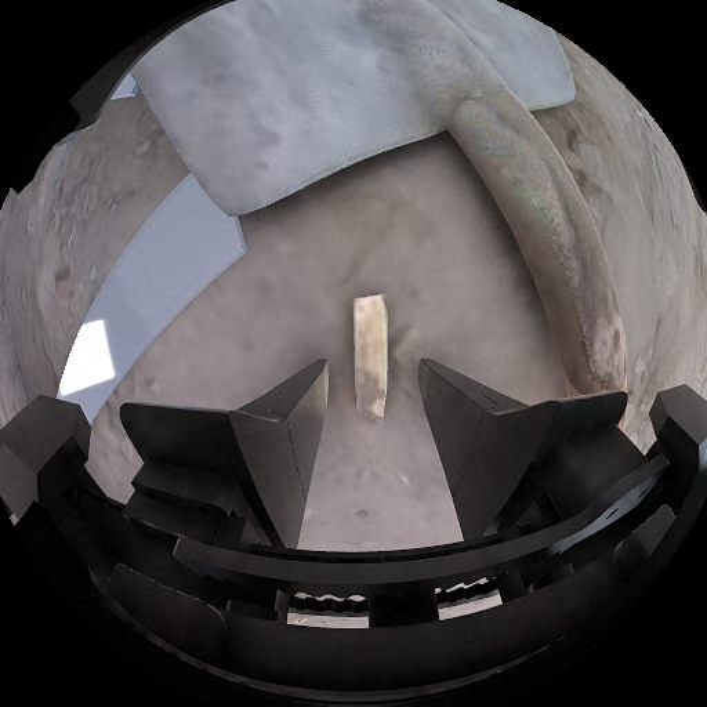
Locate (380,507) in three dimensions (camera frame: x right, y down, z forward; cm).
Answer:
(1.6, 9.3, 14.0)

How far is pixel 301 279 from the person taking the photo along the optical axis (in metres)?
0.103

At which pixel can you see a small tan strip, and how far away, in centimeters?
(369, 307), 10.2 centimeters

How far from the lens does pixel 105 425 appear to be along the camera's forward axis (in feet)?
0.418

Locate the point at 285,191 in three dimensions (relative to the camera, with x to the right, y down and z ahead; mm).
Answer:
(-25, -58, 80)

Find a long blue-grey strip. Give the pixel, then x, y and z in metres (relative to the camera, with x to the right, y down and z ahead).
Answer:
(158, 261), at (-0.091, -0.043, 0.093)

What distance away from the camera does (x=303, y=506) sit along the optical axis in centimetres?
7.1

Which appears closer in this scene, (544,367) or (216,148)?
(216,148)

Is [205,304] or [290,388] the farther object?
[205,304]

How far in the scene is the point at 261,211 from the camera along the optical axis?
0.094 meters

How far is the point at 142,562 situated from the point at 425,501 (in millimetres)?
150

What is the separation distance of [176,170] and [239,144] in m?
0.054

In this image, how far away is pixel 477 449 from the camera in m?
0.061

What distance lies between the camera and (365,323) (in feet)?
0.342

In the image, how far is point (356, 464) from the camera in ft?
0.424

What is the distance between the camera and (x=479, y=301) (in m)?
0.106

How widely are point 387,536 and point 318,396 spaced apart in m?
0.132

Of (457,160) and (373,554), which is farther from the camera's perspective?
(457,160)

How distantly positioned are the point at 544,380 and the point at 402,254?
10.2cm
